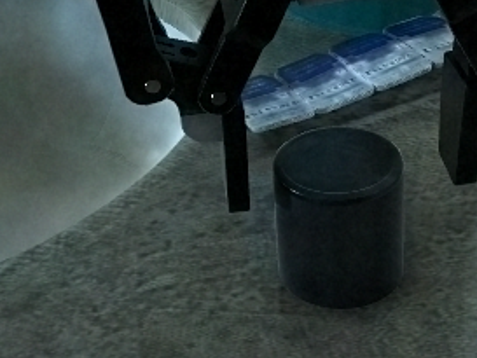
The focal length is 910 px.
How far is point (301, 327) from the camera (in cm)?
30.0
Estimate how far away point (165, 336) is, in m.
0.304
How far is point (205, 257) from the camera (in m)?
0.333
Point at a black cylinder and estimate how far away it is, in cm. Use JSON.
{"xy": [336, 212], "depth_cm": 27.8}
